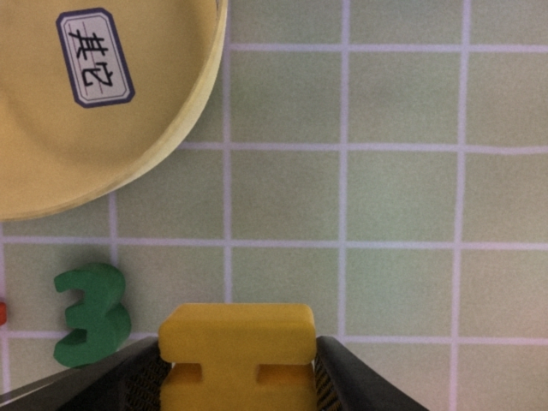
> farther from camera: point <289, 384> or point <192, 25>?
point <192, 25>
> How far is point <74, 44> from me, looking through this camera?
117 millimeters
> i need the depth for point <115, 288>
115 millimeters
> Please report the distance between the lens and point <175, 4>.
116 millimeters
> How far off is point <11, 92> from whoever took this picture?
118 millimeters
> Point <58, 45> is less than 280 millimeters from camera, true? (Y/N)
Y
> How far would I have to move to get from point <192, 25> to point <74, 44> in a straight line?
47 millimeters
